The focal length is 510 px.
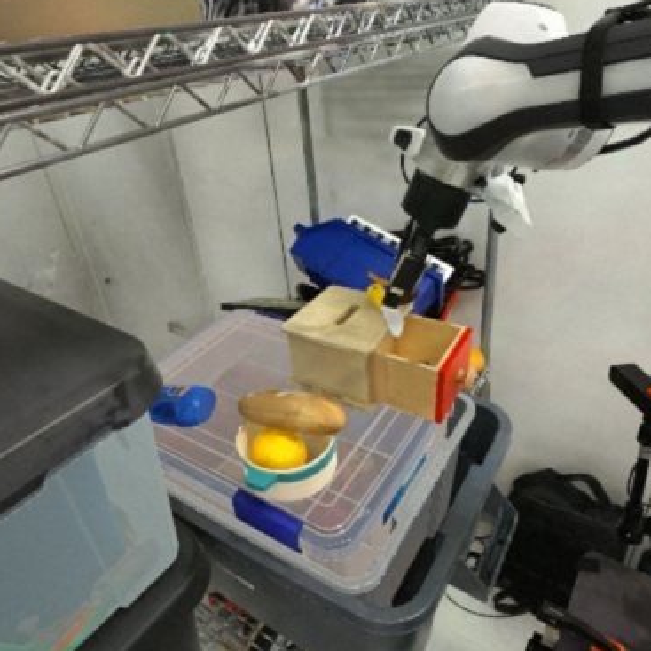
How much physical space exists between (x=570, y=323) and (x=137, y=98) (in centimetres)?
120.1

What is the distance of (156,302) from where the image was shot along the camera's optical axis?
71.07 inches

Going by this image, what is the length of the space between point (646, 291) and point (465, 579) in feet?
2.685

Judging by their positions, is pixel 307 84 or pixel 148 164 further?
pixel 148 164

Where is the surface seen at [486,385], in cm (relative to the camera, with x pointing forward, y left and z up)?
(141.9, -43.3, -16.1)

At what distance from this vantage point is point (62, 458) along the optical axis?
396 millimetres

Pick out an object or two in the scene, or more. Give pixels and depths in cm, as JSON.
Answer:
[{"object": "wooden box", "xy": [327, 345], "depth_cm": 71.9}]

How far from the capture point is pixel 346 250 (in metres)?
1.165

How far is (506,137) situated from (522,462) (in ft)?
4.477

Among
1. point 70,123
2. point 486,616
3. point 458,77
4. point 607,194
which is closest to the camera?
point 458,77

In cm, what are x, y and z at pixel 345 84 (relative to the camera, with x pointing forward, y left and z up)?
(127.9, -4.7, 60.8)

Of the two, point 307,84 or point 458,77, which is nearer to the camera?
point 458,77

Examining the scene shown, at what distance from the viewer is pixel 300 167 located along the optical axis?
4.827 feet

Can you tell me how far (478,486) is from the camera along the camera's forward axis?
2.340 feet

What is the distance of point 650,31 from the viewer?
325 millimetres

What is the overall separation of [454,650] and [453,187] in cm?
136.0

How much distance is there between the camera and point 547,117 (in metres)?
0.378

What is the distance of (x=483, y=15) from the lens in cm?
50.5
